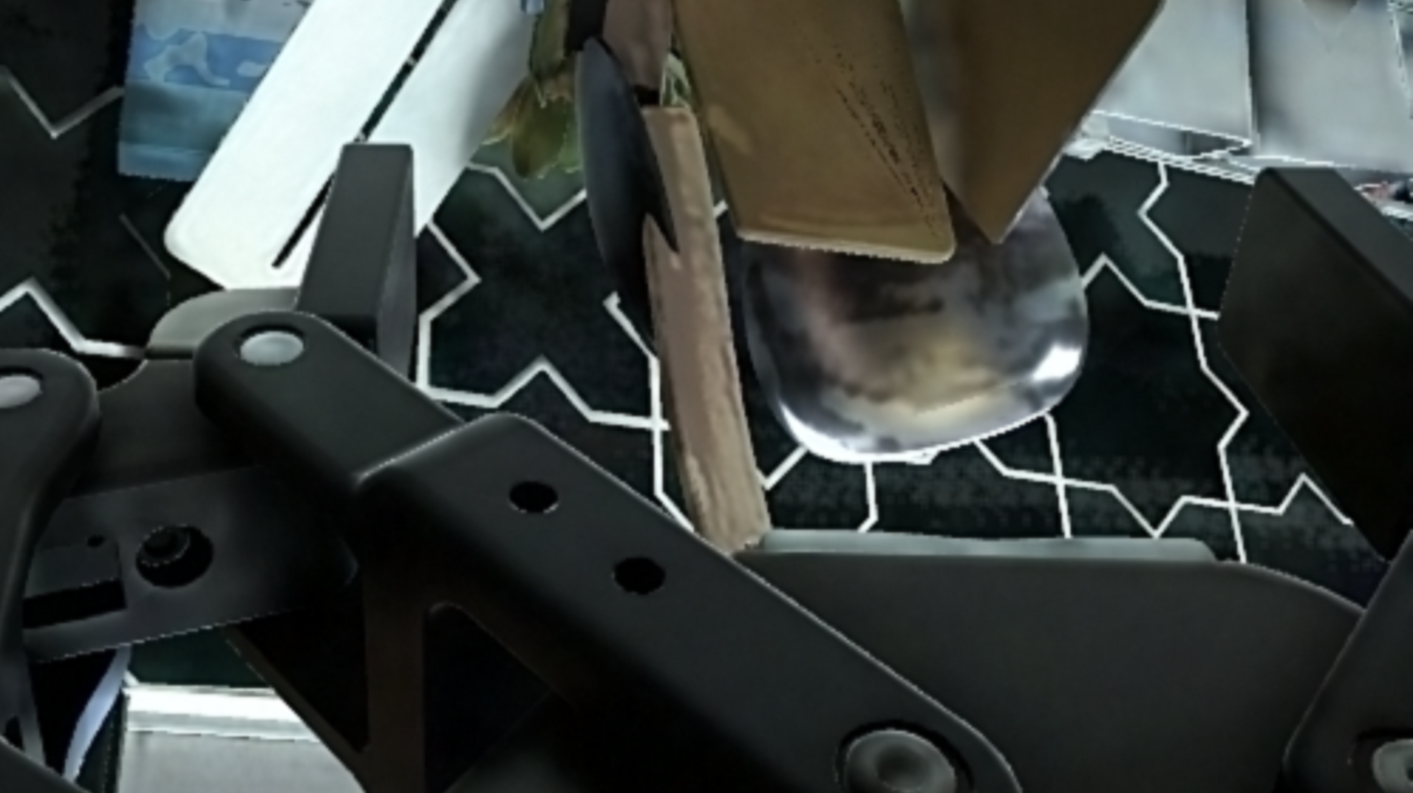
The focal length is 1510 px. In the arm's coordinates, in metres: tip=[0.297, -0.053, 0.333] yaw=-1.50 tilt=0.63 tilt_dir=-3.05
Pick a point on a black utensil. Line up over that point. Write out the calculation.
Black utensil: at (613, 179)
Where the gripper would land: above the image
Gap right in the image ≈ -0.008 m
Gap up in the image ≈ -0.193 m
Image right, in the arm's axes = (cos(yaw), sin(yaw)) = (cos(-1.50), sin(-1.50)) = (0.071, -0.997)
Image up, in the arm's axes = (-sin(yaw), cos(yaw)) = (0.997, 0.071)
Move = gap right × image right + gap up × image up = -0.008 × (0.071, -0.997) + (-0.193) × (0.997, 0.071) = (-0.193, -0.006) m
New position = tip + move = (0.297, -0.053) + (-0.193, -0.006) = (0.104, -0.059) m
Length of the move = √((-0.193)² + (-0.006)²) = 0.193 m
Lined up to begin with (within 0.02 m)? 0.193 ≥ 0.02, so no
